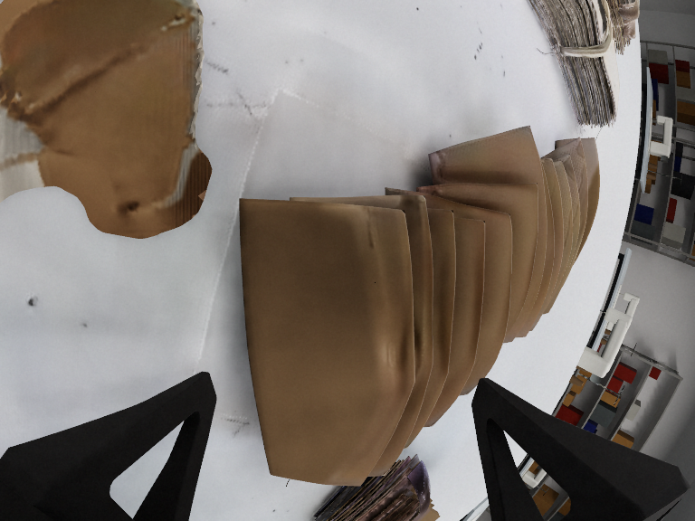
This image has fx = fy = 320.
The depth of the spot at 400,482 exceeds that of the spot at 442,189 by 5.7 cm.
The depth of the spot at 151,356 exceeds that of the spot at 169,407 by 3.5 cm.
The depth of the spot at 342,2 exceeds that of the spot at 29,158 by 4.5 cm.
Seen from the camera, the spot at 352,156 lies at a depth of 13.4 cm.
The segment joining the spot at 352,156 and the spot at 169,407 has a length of 11.7 cm.
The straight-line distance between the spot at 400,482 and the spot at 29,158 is 28.2 cm.
